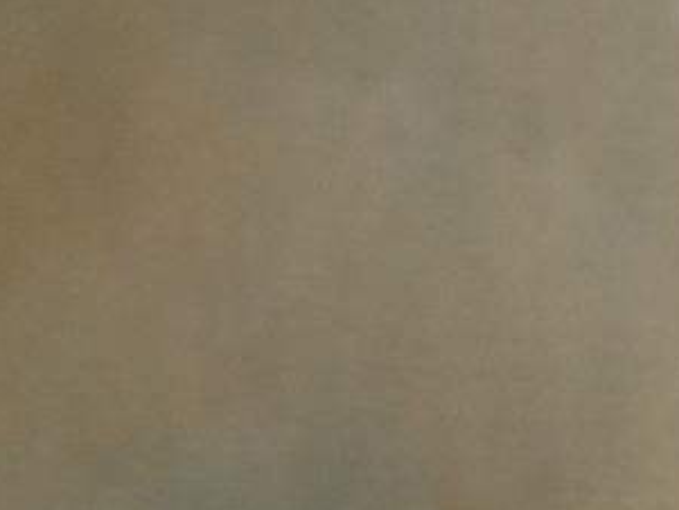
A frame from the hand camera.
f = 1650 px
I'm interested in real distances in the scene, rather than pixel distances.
spatial distance the spot at (558, 195) to the spot at (183, 113) = 1.7 centimeters.
distance from camera to the spot at (28, 402) = 8.6 centimeters.
sensor-to-spot at (558, 195) distance = 7.5 centimeters.
Euclidean distance the spot at (283, 265) to the spot at (346, 113) = 0.9 centimeters.
